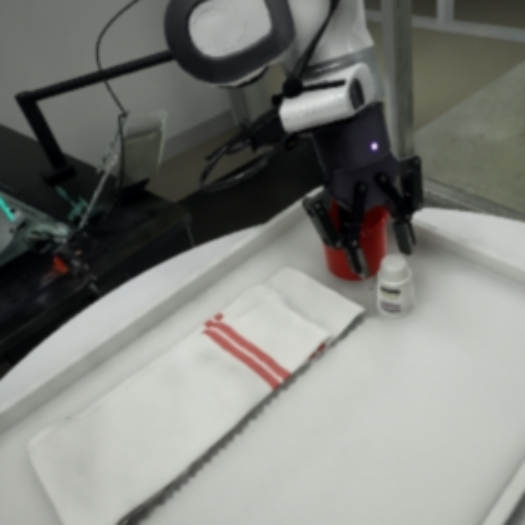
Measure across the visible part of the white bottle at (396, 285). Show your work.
Real size ≈ 7.9 cm
Edges: (396, 253), (396, 319)
Size in the image = 319 - 253 = 66 px
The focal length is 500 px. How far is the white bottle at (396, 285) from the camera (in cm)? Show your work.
Distance from the camera = focal length * real size / size in the image = 500 * 7.9 / 66 = 59.8 cm
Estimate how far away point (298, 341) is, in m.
0.563
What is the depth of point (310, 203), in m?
0.492
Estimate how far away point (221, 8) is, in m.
0.410
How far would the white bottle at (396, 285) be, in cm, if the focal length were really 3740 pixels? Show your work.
Distance from the camera = focal length * real size / size in the image = 3740 * 7.9 / 66 = 447.7 cm
